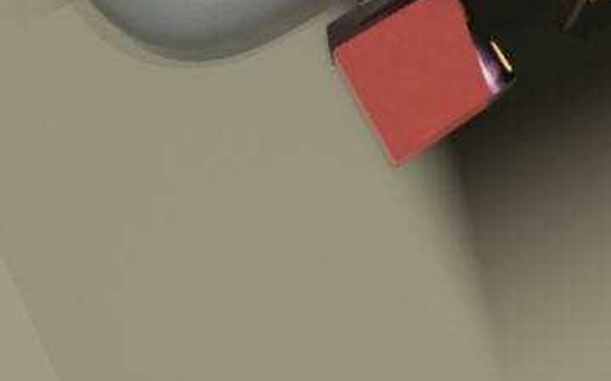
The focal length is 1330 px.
- The spot at (437, 77) — depth?
- 2.12 meters.
- How far away does the spot at (168, 0) sit from the point where this was shot?
- 2.00 meters.
- Tell me the distance from the viewpoint to the spot at (401, 41).
- 2.13 meters.
- Roughly how far is the spot at (440, 97) from the spot at (437, 77) in the actual scene?
- 0.03 meters.
- What's the z-distance of the spot at (440, 97) from the camera?
- 2.11 meters.
- How far does the spot at (403, 71) lie from the point of view of this shot?
- 2.12 meters.
